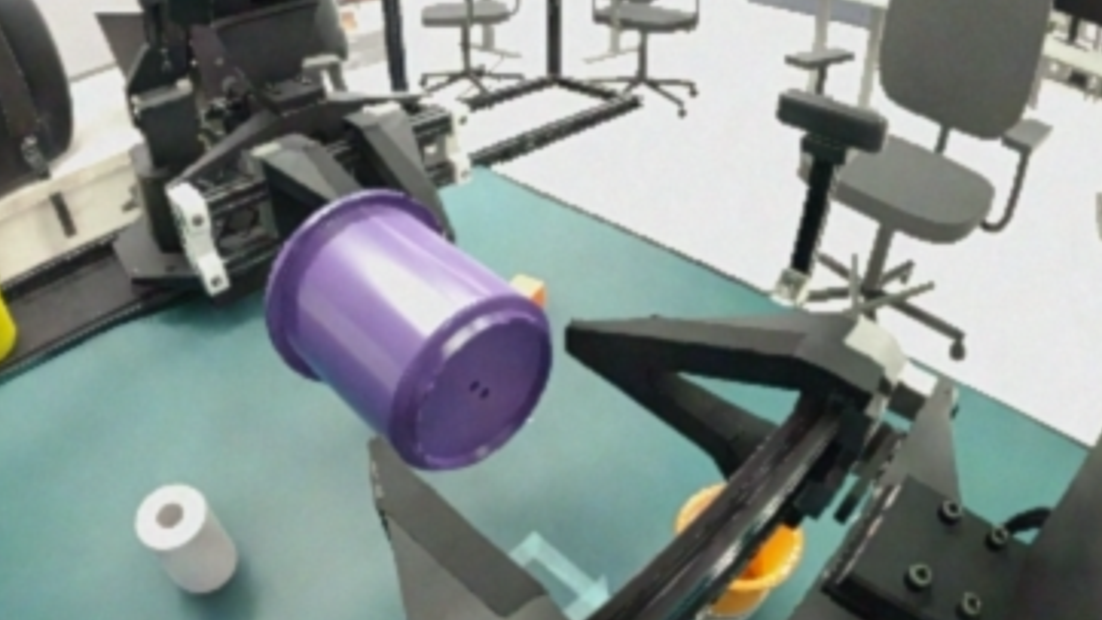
Tell me if the purple cup near (410, 294) is wider than 1 inch. Return a boolean. True
how long the purple cup near (410, 294) is? Reply in plain English. From one end to the other, the purple cup near (410, 294) is roughly 3.8 inches.
Give me the range from the camera to the purple cup near (410, 294). Reply in plain English. From where the picture was taken, the purple cup near (410, 294) is about 6.5 inches away.
